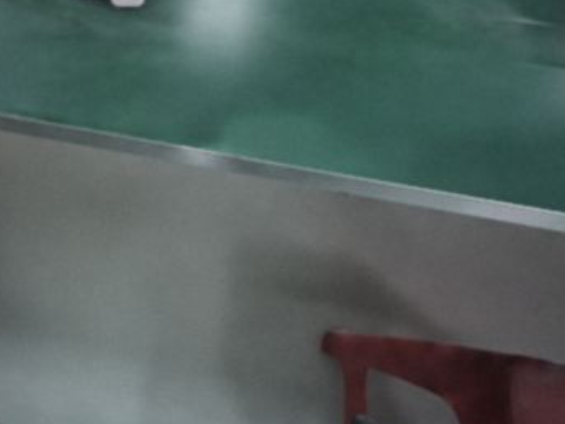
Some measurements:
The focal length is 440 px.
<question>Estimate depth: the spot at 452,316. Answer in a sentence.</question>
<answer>Looking through the camera, the spot at 452,316 is about 1172 mm away.</answer>
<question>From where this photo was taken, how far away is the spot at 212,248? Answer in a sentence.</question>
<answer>The spot at 212,248 lies at roughly 1053 mm from the camera.</answer>
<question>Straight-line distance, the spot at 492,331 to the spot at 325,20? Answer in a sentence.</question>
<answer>Between the spot at 492,331 and the spot at 325,20, the distance is 982 mm.</answer>
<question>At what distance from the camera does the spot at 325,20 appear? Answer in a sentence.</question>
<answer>The spot at 325,20 lies at roughly 374 mm from the camera.</answer>
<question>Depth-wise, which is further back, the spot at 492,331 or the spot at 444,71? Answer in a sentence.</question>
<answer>Comparing the spot at 444,71 and the spot at 492,331, the more distant object is the spot at 492,331.</answer>
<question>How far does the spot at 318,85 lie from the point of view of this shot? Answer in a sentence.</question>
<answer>Relative to the camera, the spot at 318,85 sits at a depth of 348 mm.</answer>
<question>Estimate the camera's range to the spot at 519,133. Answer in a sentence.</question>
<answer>The spot at 519,133 lies at roughly 379 mm from the camera.</answer>
